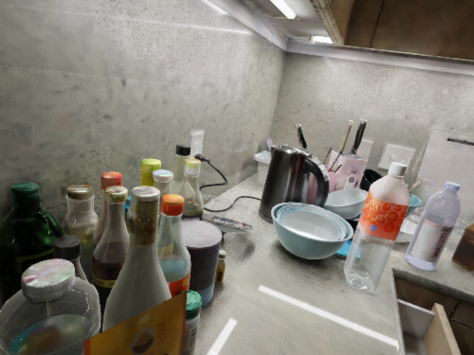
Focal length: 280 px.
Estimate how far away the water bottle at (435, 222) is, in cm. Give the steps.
Actual span ~ 25.4 cm
Edge pixels: (416, 266), (454, 183)
Apparent span = sqrt((454 - 416)**2 + (266 - 183)**2) = 91 px
Distance from the camera = focal length * actual span / apparent span = 280 * 25.4 / 91 = 78.2 cm
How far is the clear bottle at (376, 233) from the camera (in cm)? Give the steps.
Actual span ~ 30.2 cm
Edge pixels: (358, 288), (400, 163)
Apparent span = sqrt((400 - 358)**2 + (288 - 163)**2) = 132 px
Distance from the camera = focal length * actual span / apparent span = 280 * 30.2 / 132 = 64.1 cm
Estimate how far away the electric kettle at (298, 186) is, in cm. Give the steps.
Actual span ~ 20.1 cm
Edge pixels: (265, 180), (328, 192)
Apparent span = sqrt((328 - 265)**2 + (192 - 180)**2) = 64 px
Distance from the camera = focal length * actual span / apparent span = 280 * 20.1 / 64 = 87.9 cm
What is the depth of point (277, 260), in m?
0.724
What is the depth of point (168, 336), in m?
0.328
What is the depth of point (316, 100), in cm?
134.4
